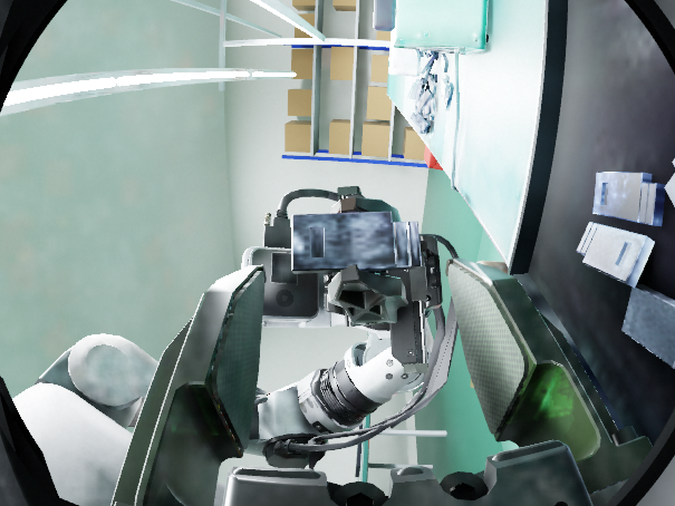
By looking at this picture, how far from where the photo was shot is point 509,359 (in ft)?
0.22

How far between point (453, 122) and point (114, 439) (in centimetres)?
51.6

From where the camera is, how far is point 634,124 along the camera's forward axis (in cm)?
10.9

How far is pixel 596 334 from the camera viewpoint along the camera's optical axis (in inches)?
5.34

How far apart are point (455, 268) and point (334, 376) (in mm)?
235

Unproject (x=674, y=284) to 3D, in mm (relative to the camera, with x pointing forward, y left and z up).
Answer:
(89, -114, -13)

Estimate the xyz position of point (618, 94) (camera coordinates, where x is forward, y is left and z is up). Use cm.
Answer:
(11.7, -12.2, 6.7)

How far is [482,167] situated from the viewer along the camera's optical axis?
343mm

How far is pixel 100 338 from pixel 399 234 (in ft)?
0.89

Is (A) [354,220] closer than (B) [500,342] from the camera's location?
No

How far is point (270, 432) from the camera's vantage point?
1.010 feet

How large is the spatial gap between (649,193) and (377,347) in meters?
0.22

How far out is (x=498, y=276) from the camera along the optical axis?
0.08 metres

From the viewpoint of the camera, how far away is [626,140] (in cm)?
11.6

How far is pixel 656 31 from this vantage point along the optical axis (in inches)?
0.36

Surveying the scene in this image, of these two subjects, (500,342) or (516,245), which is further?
(516,245)

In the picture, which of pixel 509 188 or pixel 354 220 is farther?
pixel 509 188
